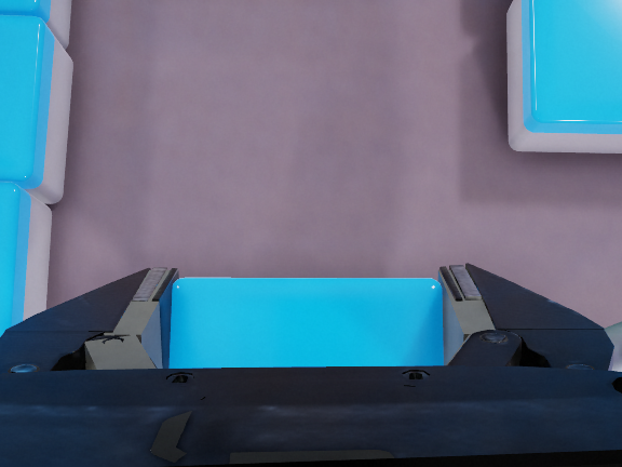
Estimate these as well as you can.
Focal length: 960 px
closer one (point x=567, y=397, point x=211, y=349) ... point x=567, y=397
real distance point x=211, y=349 to point x=37, y=391 (cm) ... 8.0
point x=525, y=31-point x=113, y=440 closer to camera ... point x=113, y=440
est. distance point x=461, y=395 to point x=528, y=356 (cm) ... 5.3
deeper object, point x=528, y=356 vs point x=461, y=395 ... point x=528, y=356
distance from camera to point x=37, y=391 (cm) ... 9.9
